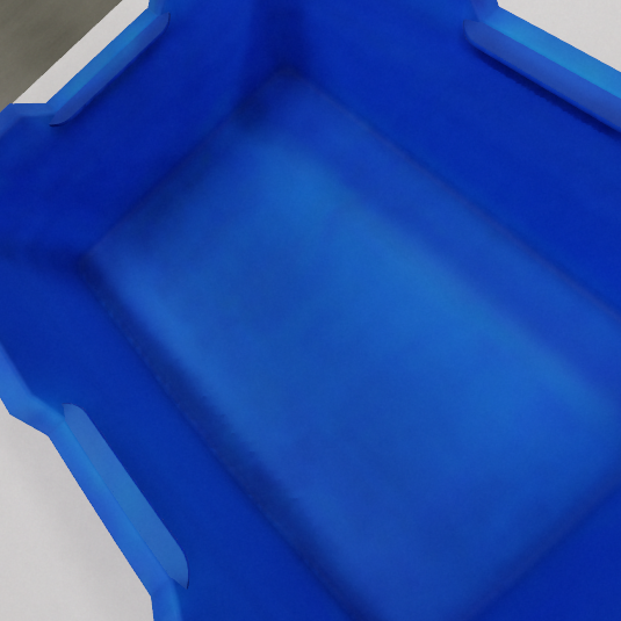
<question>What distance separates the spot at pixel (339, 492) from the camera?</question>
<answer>About 0.181 metres.</answer>
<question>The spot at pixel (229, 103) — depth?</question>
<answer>About 0.216 metres.</answer>
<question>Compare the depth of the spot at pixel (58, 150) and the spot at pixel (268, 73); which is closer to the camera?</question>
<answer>The spot at pixel (58, 150).</answer>
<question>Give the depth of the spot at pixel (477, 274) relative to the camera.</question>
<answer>About 0.201 metres.</answer>
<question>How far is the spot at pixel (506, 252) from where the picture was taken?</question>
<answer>About 0.203 metres.</answer>
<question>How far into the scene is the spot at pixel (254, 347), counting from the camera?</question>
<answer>About 0.195 metres.</answer>
